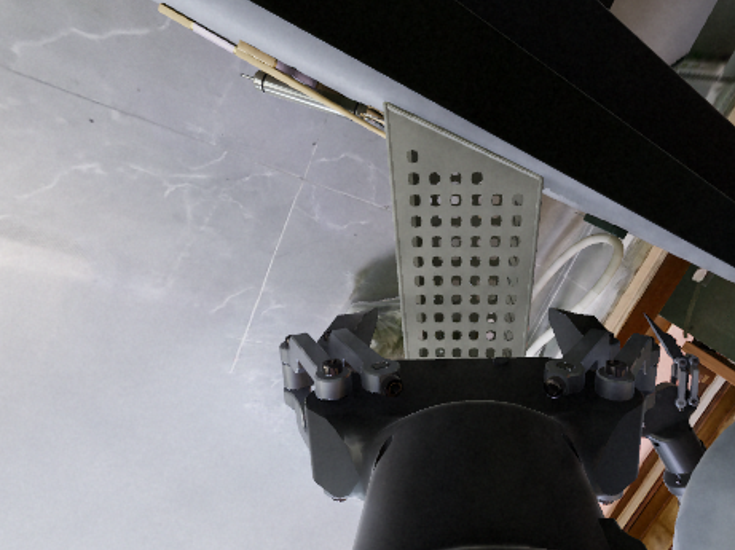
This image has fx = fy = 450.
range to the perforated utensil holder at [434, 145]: 206 millimeters
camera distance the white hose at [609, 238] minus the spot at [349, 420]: 605 millimeters
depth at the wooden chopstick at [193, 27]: 396 millimeters
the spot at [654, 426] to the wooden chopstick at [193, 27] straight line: 605 millimeters
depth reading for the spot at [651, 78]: 143 millimeters
